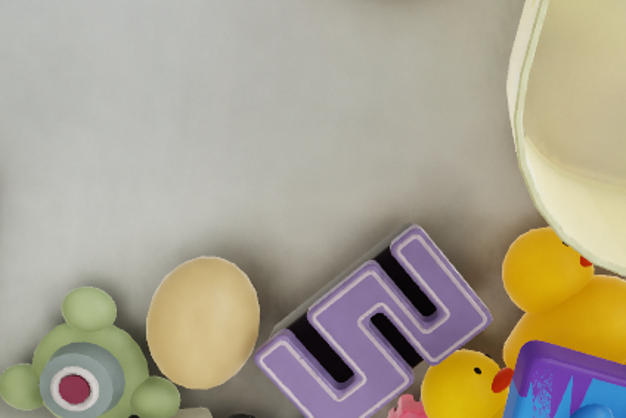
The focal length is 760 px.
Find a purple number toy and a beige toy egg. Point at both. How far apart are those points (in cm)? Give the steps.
Purple number toy: pixel (353, 325), depth ≈ 23.9 cm
Beige toy egg: pixel (201, 318), depth ≈ 23.2 cm
Offset in the image plane ≈ 4.6 cm
Depth offset = 23.9 − 23.2 = 0.7 cm
Distance = √(offset in the image plane² + depth offset²) = √(4.6² + 0.7²) = 4.7 cm
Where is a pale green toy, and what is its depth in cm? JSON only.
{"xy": [86, 383], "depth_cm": 24.8}
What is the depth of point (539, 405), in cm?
21.9
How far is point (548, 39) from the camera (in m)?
0.25
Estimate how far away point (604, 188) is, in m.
0.26
